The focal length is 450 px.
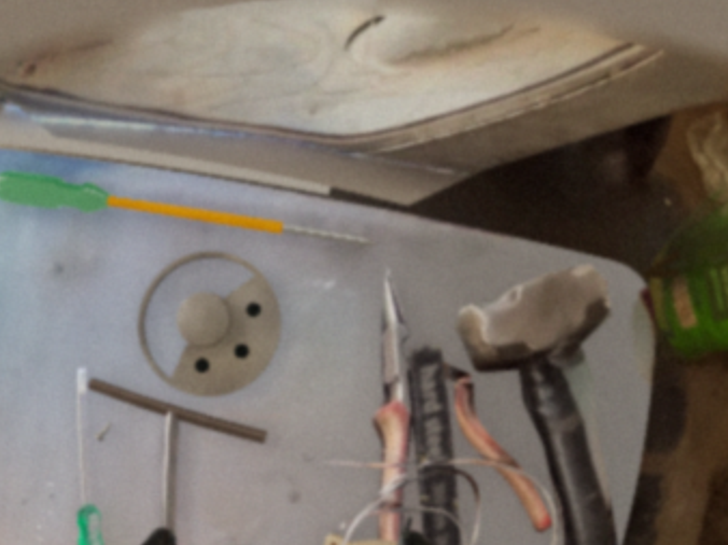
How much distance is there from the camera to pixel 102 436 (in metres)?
0.229

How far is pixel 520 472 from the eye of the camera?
0.239 metres

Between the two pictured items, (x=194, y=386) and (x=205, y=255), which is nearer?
(x=194, y=386)

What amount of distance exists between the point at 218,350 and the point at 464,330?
0.141 m

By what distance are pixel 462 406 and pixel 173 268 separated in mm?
191

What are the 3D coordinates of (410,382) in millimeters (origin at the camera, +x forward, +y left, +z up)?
(255, -27, -63)

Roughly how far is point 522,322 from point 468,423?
0.065 m

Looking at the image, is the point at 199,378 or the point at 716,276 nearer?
the point at 199,378

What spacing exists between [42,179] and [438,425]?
0.981 feet

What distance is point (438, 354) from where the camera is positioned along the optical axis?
26.0 centimetres

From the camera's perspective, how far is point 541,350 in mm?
241

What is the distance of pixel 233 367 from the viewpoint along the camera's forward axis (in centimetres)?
25.0

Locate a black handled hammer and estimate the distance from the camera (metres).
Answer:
(554, 313), 0.252 metres

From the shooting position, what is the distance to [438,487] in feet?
0.795

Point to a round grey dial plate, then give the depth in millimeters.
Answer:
(207,328), 247 millimeters

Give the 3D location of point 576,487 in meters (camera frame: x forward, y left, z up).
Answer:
(0.225, -0.126, -0.125)

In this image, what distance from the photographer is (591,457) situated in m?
0.227

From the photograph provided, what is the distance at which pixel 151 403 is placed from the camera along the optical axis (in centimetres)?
23.4

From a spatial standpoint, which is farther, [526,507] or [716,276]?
[716,276]
